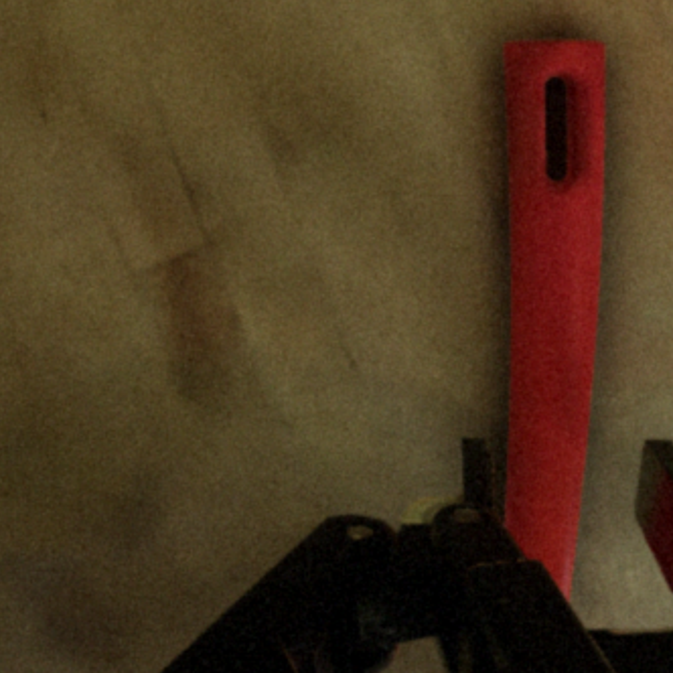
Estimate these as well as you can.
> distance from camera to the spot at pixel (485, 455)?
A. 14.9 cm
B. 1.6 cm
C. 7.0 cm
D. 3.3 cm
A. 14.9 cm
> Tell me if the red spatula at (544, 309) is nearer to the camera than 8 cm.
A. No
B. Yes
A. No
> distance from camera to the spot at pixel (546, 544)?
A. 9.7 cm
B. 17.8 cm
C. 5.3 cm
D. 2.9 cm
B. 17.8 cm
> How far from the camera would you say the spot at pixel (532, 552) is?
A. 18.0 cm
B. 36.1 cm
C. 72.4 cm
A. 18.0 cm
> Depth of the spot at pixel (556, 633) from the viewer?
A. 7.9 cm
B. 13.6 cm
A. 7.9 cm
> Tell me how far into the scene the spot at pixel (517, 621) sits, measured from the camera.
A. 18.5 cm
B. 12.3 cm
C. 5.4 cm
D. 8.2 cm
D. 8.2 cm
